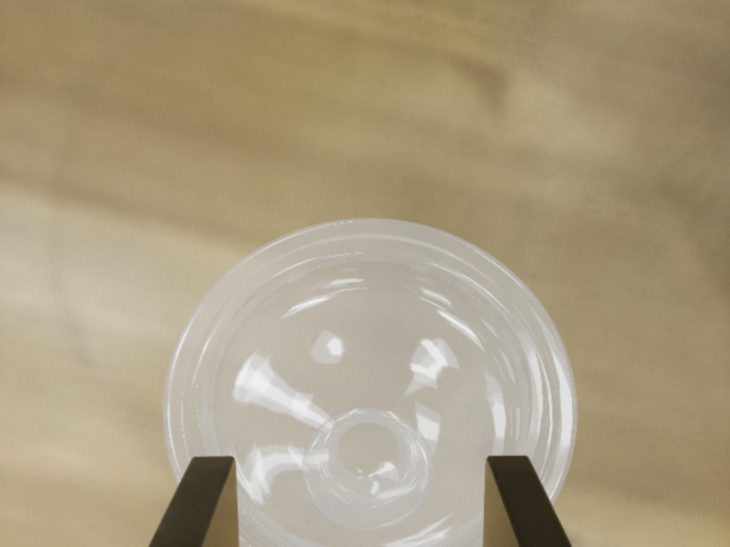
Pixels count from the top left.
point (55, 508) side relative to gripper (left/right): Left
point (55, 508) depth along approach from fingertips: 52 millimetres
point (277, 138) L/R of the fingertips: Left
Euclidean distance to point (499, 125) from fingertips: 87 millimetres
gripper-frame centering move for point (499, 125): 31 millimetres right; 64 millimetres up
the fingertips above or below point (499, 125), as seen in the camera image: Below
